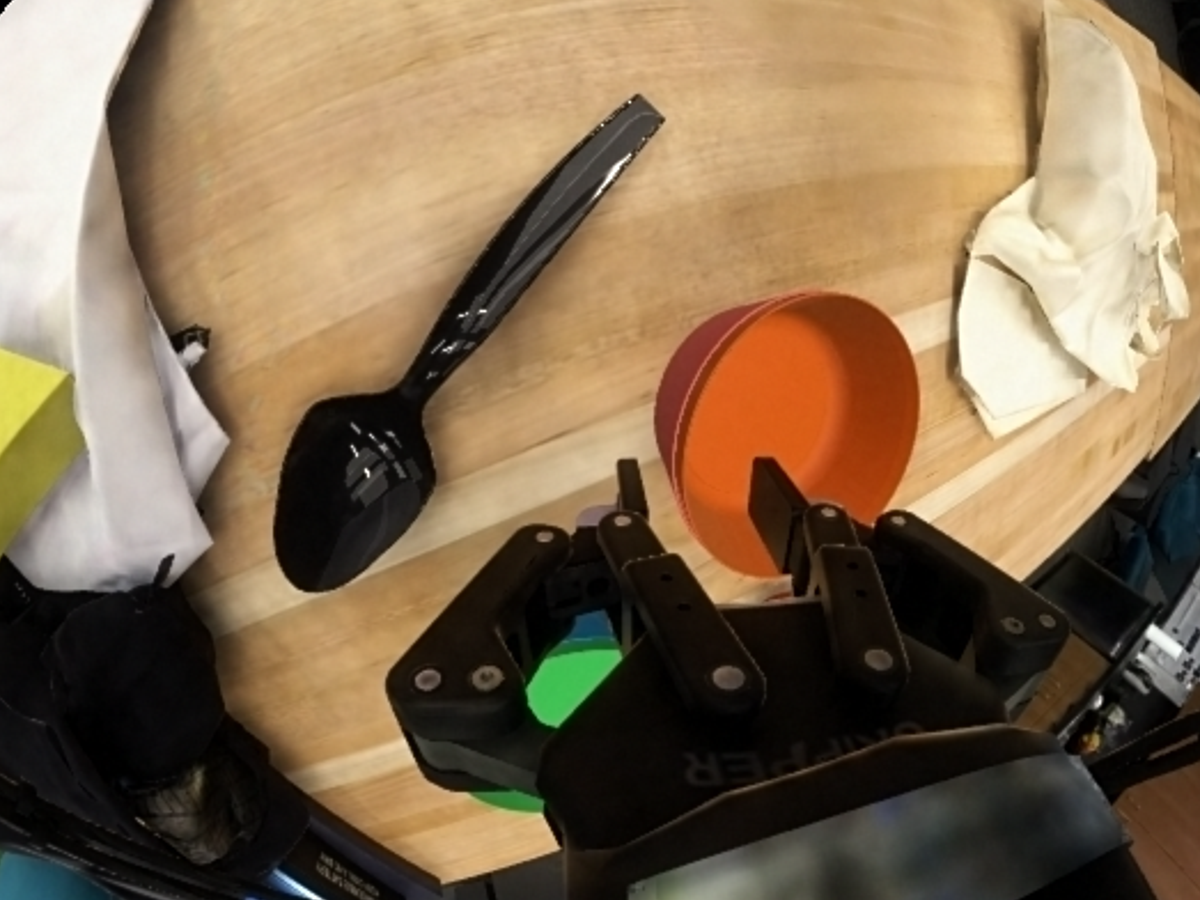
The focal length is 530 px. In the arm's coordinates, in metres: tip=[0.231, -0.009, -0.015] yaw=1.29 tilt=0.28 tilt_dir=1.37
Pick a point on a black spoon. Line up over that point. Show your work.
Black spoon: at (340, 501)
Spot straight below the gripper: (684, 472)
Offset right in the picture: about -0.124 m
Offset up in the picture: about -0.011 m
Picture right, in the arm's axes = (cos(yaw), sin(yaw)) = (cos(1.29), sin(1.29)) = (0.277, 0.961)
Picture up, in the arm's axes = (-sin(yaw), cos(yaw)) = (-0.961, 0.277)
Move = offset right * picture right + offset up * picture up = -0.124 * (0.277, 0.961) + (-0.011) * (-0.961, 0.277) = (-0.024, -0.122) m
Goal = tip + move = (0.231, -0.009) + (-0.024, -0.122) = (0.207, -0.131) m
Length of the move = sqrt((-0.024)^2 + (-0.122)^2) = 0.124 m
Lined up before moving (within 0.02 m)? 0.124 >= 0.02, so no
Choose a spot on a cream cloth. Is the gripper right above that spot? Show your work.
Cream cloth: at (1070, 272)
Spot straight below the gripper: (684, 472)
Offset right in the picture: about 0.281 m
Offset up in the picture: about 0.091 m
Picture right, in the arm's axes = (cos(yaw), sin(yaw)) = (cos(1.29), sin(1.29)) = (0.277, 0.961)
Picture up, in the arm's axes = (-sin(yaw), cos(yaw)) = (-0.961, 0.277)
Move = offset right * picture right + offset up * picture up = 0.281 * (0.277, 0.961) + 0.091 * (-0.961, 0.277) = (-0.010, 0.295) m
Goal = tip + move = (0.231, -0.009) + (-0.010, 0.295) = (0.221, 0.286) m
Length of the move = sqrt((-0.010)^2 + 0.295^2) = 0.295 m
Lined up (within 0.02 m)? 0.295 >= 0.02, so no
